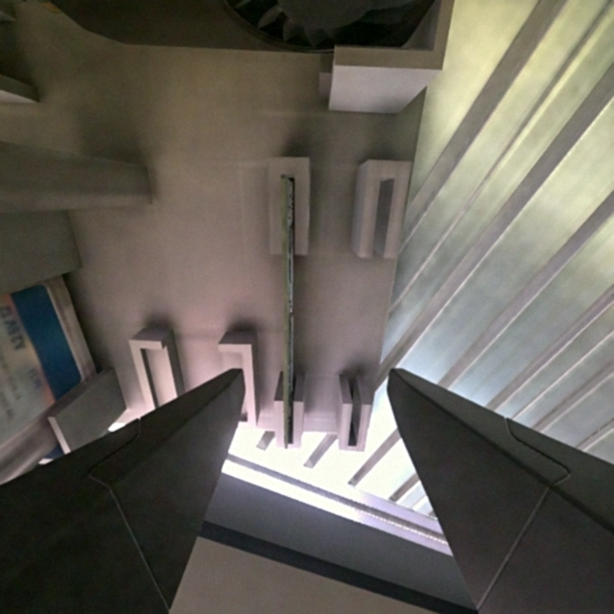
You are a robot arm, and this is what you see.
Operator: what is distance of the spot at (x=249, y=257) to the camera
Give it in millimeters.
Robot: ~133mm
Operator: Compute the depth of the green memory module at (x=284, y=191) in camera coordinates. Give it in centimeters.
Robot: ~9.2cm
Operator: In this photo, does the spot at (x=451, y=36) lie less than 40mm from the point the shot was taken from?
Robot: Nope
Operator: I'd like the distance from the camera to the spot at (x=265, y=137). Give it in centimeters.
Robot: ~11.2cm
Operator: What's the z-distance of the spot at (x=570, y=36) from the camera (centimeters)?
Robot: ~10.3cm
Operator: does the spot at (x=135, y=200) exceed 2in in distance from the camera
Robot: Yep
